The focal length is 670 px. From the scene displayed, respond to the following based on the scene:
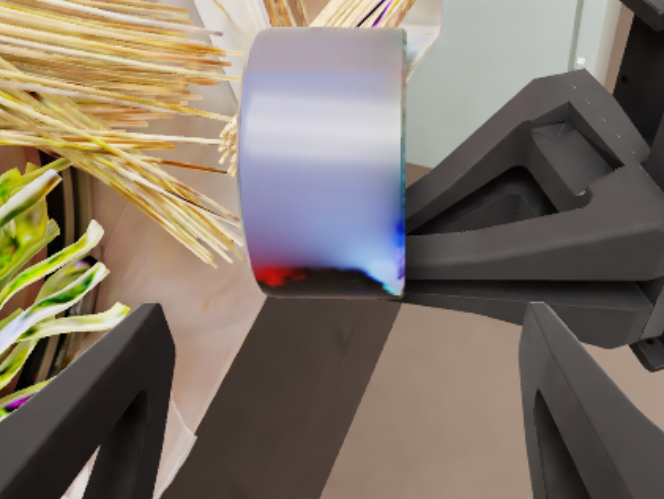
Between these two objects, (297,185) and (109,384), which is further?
(297,185)

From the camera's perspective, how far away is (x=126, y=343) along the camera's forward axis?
10.5 centimetres

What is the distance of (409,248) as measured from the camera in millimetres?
171

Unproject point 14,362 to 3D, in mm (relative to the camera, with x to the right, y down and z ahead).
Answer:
(-151, 54, 336)

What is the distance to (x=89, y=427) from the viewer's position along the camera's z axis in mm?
93

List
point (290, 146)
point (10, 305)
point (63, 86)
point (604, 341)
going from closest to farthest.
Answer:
point (290, 146), point (604, 341), point (63, 86), point (10, 305)

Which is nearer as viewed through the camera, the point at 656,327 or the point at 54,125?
the point at 656,327

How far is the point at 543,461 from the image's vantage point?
0.342ft

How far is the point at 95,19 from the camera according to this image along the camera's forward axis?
1.035 ft

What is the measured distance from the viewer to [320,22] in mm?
377

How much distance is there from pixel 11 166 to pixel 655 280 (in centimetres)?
31.3

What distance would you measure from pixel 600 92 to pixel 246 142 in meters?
0.108

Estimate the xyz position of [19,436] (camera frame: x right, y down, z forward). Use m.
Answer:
(-0.037, 0.022, 0.084)

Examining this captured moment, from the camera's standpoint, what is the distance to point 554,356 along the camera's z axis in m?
0.095

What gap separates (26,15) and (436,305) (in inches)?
8.45

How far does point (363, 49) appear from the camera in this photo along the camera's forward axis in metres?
0.139

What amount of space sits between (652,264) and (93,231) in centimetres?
27.2
